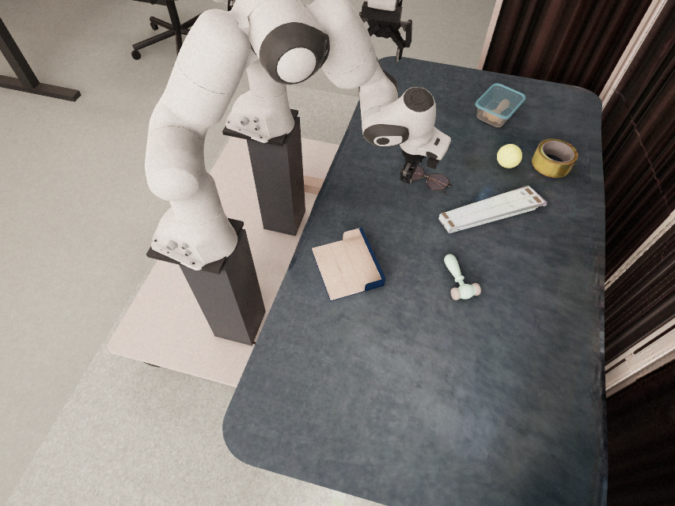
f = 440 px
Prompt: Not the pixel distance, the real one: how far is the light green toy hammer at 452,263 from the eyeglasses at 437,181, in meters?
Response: ~0.298 m.

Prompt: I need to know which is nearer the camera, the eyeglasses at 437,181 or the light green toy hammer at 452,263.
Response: The light green toy hammer.

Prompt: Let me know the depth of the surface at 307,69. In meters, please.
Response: ~0.736 m.

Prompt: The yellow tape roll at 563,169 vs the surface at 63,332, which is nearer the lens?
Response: The yellow tape roll at 563,169.

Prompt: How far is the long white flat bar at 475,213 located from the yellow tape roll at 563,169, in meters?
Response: ~0.335 m.

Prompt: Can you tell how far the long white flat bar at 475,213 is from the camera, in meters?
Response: ~1.252 m.

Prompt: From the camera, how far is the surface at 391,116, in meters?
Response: ~1.035 m.

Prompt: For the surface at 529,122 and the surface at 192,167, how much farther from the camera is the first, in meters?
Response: ~0.662 m.

